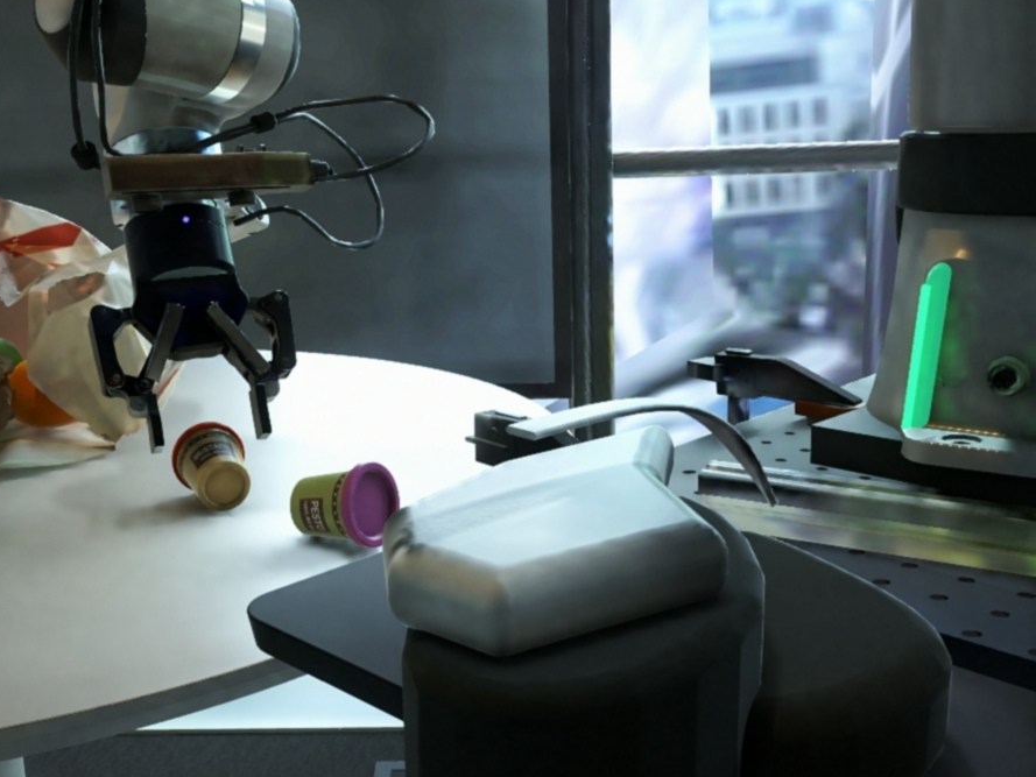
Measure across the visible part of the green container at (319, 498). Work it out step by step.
Real size ≈ 3.8 cm
Edges: (319, 475), (320, 536)
Size in the image = √((320 - 319)² + (536 - 475)²) = 61 px
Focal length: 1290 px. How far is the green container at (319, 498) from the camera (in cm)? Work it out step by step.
Depth = focal length × real size / size in the image = 1290 × 3.8 / 61 = 80.4 cm
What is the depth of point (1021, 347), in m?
0.56
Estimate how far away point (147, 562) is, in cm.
79.0
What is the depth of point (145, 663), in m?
0.64
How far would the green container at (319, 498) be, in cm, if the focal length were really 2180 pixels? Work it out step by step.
Depth = focal length × real size / size in the image = 2180 × 3.8 / 61 = 135.8 cm
